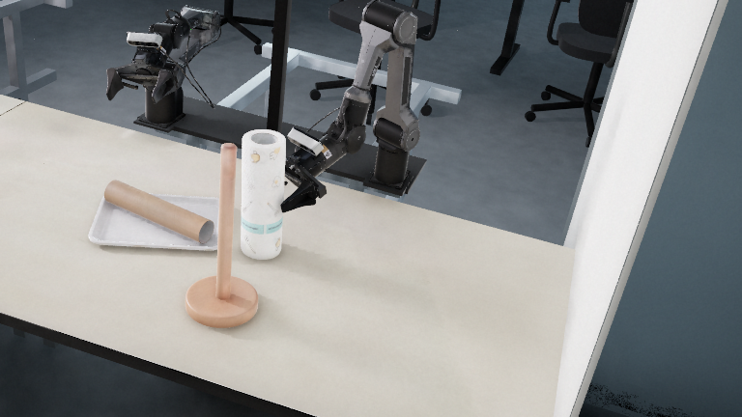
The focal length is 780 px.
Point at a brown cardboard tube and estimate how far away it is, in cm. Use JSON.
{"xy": [114, 190], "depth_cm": 160.4}
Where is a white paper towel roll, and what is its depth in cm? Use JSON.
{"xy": [255, 157], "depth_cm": 142.9}
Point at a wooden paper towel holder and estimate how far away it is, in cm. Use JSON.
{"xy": [236, 293], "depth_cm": 140.6}
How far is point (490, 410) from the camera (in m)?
1.27
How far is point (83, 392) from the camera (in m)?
2.18
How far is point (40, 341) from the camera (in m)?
2.33
